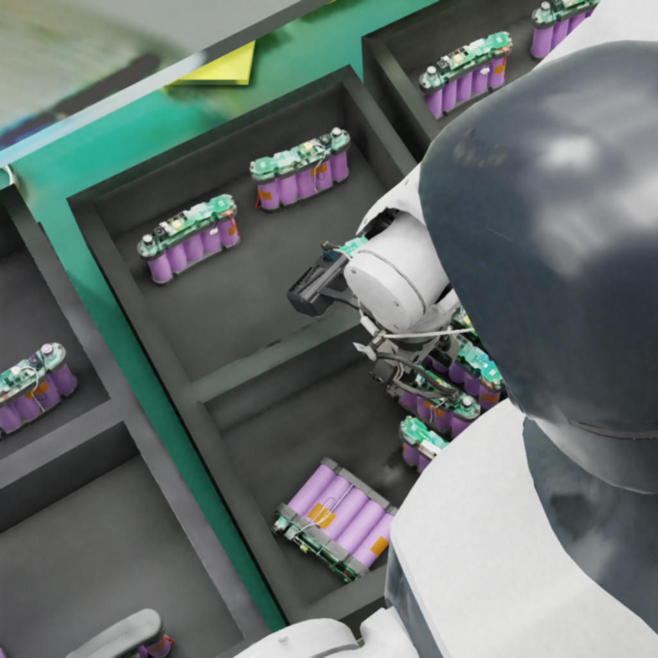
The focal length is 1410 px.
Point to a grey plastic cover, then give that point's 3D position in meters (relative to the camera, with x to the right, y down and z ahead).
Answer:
(117, 636), at (-0.185, 0.269, 1.232)

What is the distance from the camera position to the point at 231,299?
1.599 meters

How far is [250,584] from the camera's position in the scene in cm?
148.1

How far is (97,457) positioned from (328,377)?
30.7cm

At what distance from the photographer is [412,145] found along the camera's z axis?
1.637 meters

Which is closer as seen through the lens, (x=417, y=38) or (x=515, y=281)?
(x=515, y=281)

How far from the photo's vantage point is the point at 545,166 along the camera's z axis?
611 millimetres

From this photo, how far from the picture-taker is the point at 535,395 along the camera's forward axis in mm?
693

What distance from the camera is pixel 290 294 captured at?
53.29 inches

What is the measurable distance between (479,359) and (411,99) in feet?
1.061

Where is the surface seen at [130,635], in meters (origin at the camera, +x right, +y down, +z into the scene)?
(-0.174, 0.268, 1.232)

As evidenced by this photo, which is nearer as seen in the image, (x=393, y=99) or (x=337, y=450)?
(x=337, y=450)

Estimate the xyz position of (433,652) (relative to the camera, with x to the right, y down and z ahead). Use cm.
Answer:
(6.1, 19.0, 82.5)

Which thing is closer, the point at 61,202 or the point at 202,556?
the point at 202,556

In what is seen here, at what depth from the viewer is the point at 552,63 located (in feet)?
2.249

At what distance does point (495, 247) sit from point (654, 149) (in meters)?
0.090

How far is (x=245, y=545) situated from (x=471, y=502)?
25.39 inches

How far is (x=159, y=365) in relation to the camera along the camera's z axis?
1463 millimetres
